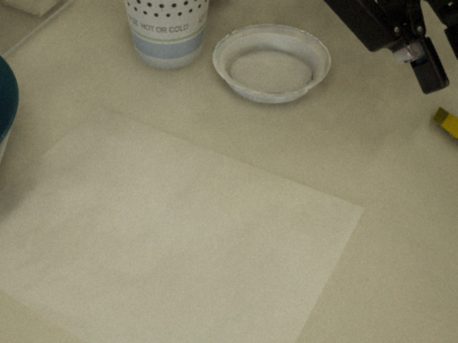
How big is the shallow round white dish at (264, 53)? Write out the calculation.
Actual size: about 9.4 cm
Edge pixels: (213, 63), (330, 63)
Apparent size = 330 - 213 = 117 px
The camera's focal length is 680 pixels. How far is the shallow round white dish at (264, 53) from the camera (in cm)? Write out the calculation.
Depth = focal length * actual size / apparent size = 680 * 9.4 / 117 = 54.6 cm
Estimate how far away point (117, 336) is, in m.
0.409
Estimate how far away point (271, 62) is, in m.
0.570
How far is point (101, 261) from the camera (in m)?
0.445
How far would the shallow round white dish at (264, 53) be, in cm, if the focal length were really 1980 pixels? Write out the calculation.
Depth = focal length * actual size / apparent size = 1980 * 9.4 / 117 = 159.1 cm
